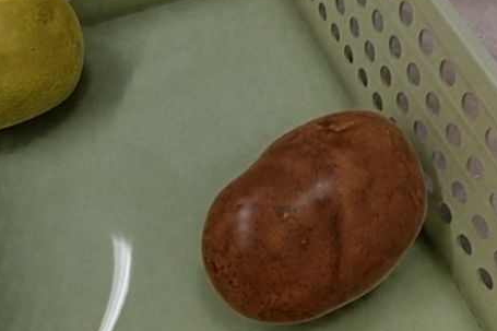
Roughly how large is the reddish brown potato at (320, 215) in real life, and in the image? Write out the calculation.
Actual span ≈ 8.2 cm
Endpoints: (205, 273), (420, 165)
Span in pixels = √((420 − 205)² + (273 − 165)²) = 241 px
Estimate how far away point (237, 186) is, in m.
0.163
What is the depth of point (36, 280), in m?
0.202
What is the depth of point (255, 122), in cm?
23.4
